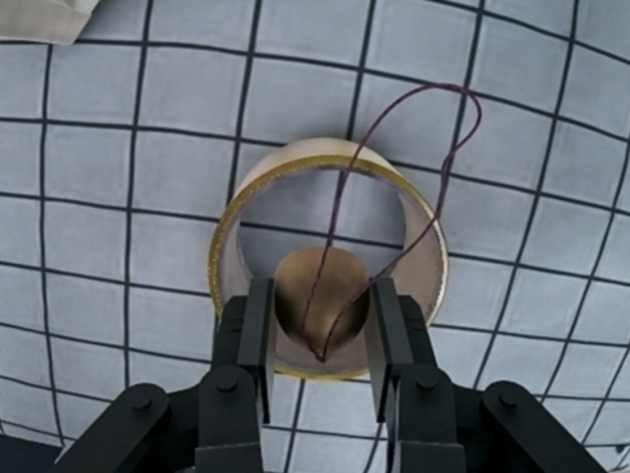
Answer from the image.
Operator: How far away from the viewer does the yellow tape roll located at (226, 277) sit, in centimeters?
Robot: 18.7 centimeters
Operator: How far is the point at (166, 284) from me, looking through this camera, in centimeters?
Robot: 23.7 centimeters
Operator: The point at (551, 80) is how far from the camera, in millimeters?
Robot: 210 millimeters
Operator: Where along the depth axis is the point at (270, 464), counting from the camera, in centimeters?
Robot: 27.3 centimeters
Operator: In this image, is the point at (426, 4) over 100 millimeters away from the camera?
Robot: Yes
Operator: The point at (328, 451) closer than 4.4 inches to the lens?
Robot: No
